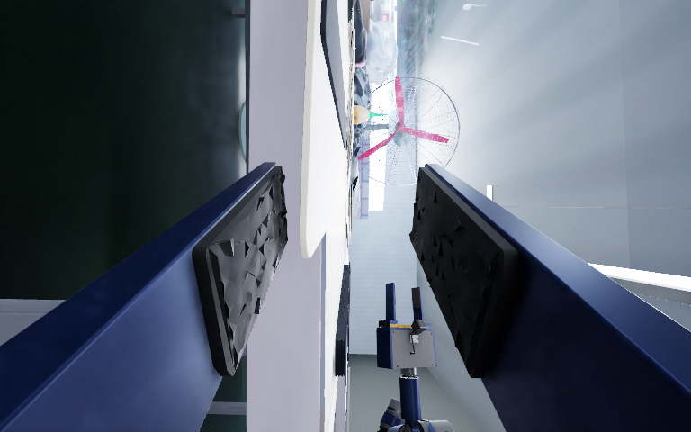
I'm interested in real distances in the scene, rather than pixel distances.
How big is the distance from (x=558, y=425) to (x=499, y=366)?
12mm

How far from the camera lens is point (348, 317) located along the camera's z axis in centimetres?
31.7

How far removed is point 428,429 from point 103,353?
74.2 cm

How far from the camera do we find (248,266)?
2.21 inches

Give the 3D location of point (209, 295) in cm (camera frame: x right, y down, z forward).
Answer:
(-2.0, 1.2, 4.1)

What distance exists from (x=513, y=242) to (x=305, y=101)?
59mm

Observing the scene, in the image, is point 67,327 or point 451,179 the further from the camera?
point 451,179

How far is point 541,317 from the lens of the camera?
3.4cm

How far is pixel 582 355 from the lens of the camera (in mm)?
28

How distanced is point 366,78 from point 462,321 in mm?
1719

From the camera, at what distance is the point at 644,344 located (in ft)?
0.078

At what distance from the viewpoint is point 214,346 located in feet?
0.146

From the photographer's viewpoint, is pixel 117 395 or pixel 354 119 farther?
pixel 354 119

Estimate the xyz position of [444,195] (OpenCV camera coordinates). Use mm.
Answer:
(22, -4, 63)

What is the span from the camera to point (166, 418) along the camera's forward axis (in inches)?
1.33

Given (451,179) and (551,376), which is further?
(451,179)

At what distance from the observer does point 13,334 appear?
28.4cm

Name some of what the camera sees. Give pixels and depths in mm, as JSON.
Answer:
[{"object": "fan", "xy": [399, 99], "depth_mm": 1888}]
